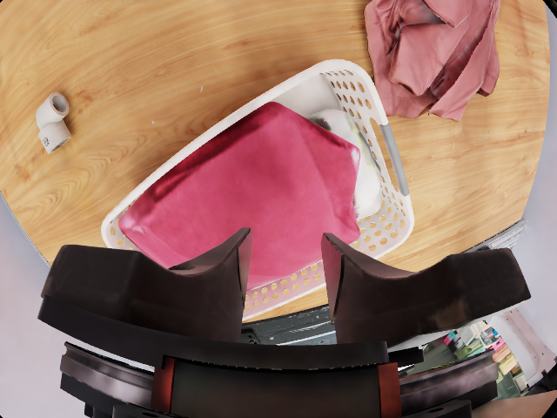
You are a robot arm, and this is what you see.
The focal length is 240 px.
<question>Which is nearer in depth, the point at (341, 320) or the white plastic basket @ (303, 96)?</question>
<answer>point at (341, 320)</answer>
<question>Which is nearer in depth, the point at (341, 232) or the point at (478, 138)?</question>
<answer>point at (341, 232)</answer>
<question>Which is nearer in depth, the point at (237, 95) or the point at (268, 136)?</question>
<answer>point at (268, 136)</answer>
<question>How much distance lies between the white pipe fitting @ (54, 137) and the point at (341, 232), point to point in m? A rough figure will do.</question>
<answer>0.33</answer>
<question>What's the distance to the white pipe fitting @ (54, 137) from the camera position in m? A rough figure will do.</question>
<answer>0.18</answer>
<question>Check whether the distance from the camera to the point at (69, 102) is below 0.12 m. True or false?</question>
<answer>False</answer>
<question>Find the depth of the point at (416, 5). (in m) A rough figure will do.</question>
<answer>0.17</answer>
